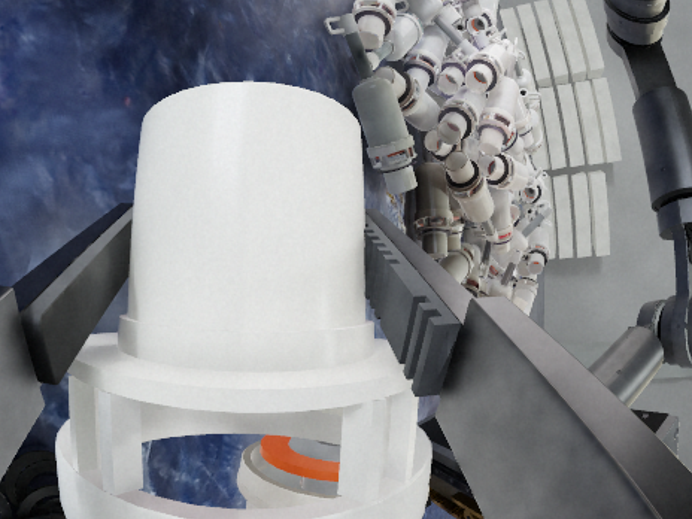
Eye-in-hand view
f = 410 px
The white plastic fitting at [243, 258] appears at a camera distance of 0.064 metres.
Point [519, 140] appears at a camera distance of 0.953 metres.
Along the camera's viewing axis, the white cylindrical housing at [491, 58] is 0.764 metres out.
Between point [378, 9] and point [291, 102], the more distant from the lens is point [378, 9].
The distance from the camera to point [236, 103] is 0.066 metres.
The distance between the camera and point [251, 422] comes out to 0.123 metres.
Of point [352, 258] and point [331, 485], the shallower in depth is point [352, 258].
The straight-line distance between the white plastic fitting at [243, 258] and point [251, 422] is 0.081 metres.
